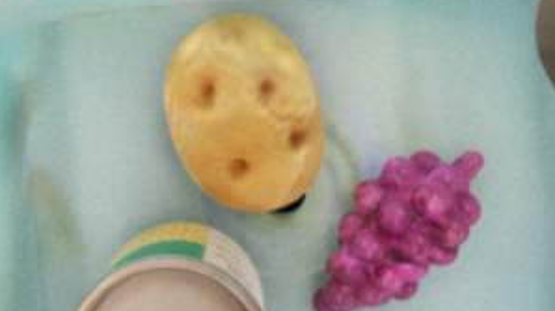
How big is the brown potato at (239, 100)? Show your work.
Physical size ≈ 7.0 cm
Edge pixels: (212, 18), (275, 208)
Apparent size = √((275 - 212)² + (208 - 18)²) = 200 px
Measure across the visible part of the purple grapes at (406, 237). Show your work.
Physical size ≈ 3.8 cm
Edge pixels: (352, 210), (452, 260)
Apparent size = √((452 - 352)² + (260 - 210)²) = 112 px
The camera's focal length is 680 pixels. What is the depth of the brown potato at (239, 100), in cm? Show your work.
Distance from the camera = focal length · physical size / apparent size = 680 · 7.0 / 200 = 23.8 cm
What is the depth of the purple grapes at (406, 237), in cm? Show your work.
Distance from the camera = focal length · physical size / apparent size = 680 · 3.8 / 112 = 23.1 cm
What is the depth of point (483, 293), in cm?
26.4
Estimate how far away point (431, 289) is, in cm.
26.4
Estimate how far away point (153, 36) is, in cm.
26.4
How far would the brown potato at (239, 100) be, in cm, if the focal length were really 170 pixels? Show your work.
Distance from the camera = focal length · physical size / apparent size = 170 · 7.0 / 200 = 6.0 cm
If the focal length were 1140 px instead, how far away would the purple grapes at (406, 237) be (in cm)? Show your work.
Distance from the camera = focal length · physical size / apparent size = 1140 · 3.8 / 112 = 38.7 cm
